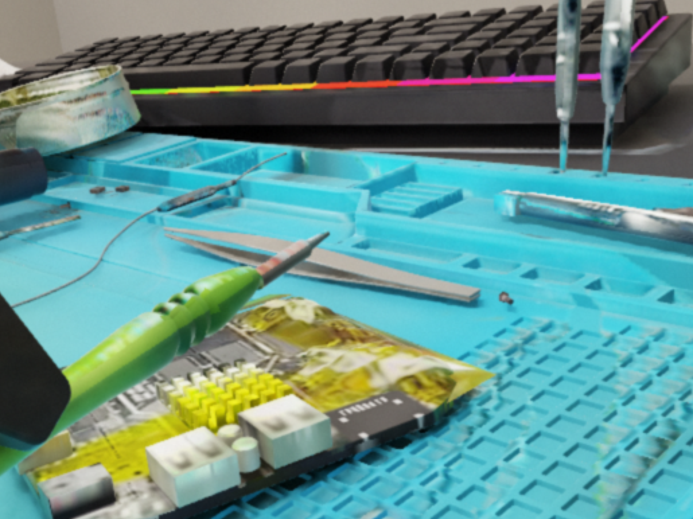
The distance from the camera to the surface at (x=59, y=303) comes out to 11.3 inches.
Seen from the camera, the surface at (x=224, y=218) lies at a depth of 14.2 inches.
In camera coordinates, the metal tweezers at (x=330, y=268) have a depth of 11.4 inches.
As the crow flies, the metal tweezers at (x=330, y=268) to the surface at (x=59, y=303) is 3.3 inches.
